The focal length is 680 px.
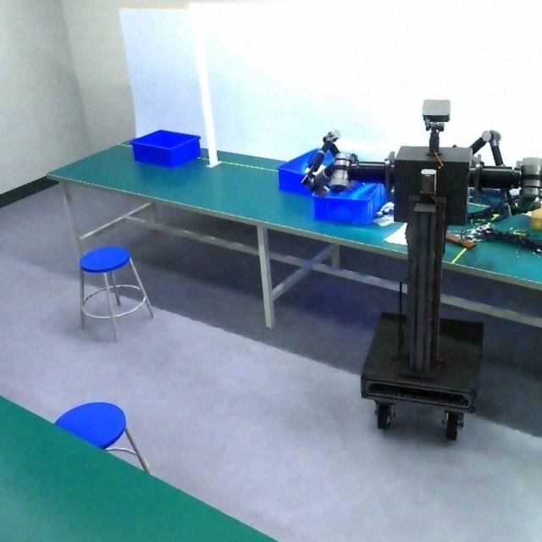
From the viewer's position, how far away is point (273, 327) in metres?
4.144

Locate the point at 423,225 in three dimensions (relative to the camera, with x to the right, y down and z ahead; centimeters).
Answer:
(60.2, -17.8, 267.2)

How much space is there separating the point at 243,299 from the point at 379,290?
0.894 metres

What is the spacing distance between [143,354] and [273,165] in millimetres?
1503

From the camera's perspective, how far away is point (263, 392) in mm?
3594

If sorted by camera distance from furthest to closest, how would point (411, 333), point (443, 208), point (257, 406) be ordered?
1. point (257, 406)
2. point (411, 333)
3. point (443, 208)

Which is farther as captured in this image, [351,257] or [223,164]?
[351,257]

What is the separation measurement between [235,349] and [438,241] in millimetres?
1604

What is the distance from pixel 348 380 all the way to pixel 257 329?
753mm

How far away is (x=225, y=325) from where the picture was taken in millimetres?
4202

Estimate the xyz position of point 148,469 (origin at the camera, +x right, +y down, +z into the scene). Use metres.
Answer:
(-0.522, 0.848, 2.898)

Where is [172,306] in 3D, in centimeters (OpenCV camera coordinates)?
(-64.8, 23.1, 446.1)

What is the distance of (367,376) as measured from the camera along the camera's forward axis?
3051 millimetres

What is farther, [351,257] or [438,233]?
[351,257]

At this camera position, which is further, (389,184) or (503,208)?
(503,208)

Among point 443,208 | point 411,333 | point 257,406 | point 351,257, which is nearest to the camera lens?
point 443,208

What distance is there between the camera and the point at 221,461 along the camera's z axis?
316.4 centimetres

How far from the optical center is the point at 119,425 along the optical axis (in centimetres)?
272.8

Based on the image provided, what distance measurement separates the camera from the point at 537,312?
4.064m

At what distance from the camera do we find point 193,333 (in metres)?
4.154

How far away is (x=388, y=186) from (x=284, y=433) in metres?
1.299

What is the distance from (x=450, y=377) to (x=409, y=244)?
0.641 m

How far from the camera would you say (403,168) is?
2.795 m
